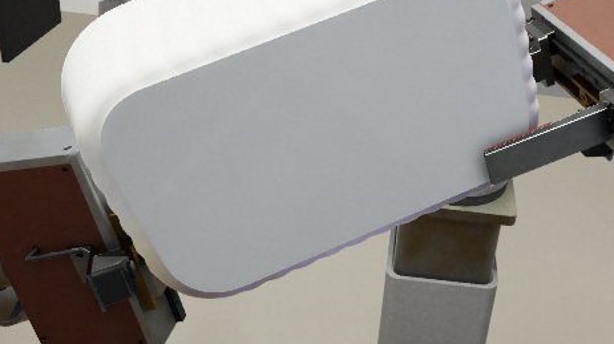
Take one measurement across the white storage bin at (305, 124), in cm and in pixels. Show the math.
Real span ≈ 22.5 cm
Edge pixels: (94, 181), (524, 20)
Span in the image = √((524 − 94)² + (181 − 20)²) = 459 px
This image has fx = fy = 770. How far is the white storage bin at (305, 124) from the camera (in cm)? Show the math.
Distance = focal length × real span / span in the image = 770 × 22.5 / 459 = 37.7 cm
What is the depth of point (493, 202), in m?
0.925
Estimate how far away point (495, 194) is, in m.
0.923
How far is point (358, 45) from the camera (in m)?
0.371
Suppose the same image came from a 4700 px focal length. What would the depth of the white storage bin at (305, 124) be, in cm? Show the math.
Distance = focal length × real span / span in the image = 4700 × 22.5 / 459 = 230.4 cm
